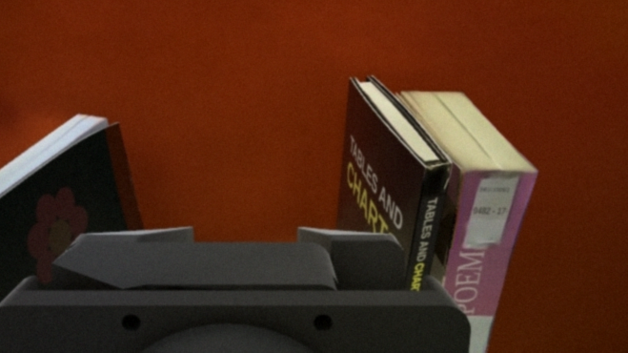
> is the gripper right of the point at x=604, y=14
no
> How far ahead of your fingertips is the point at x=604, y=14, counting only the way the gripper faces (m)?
Around 0.257 m to go.
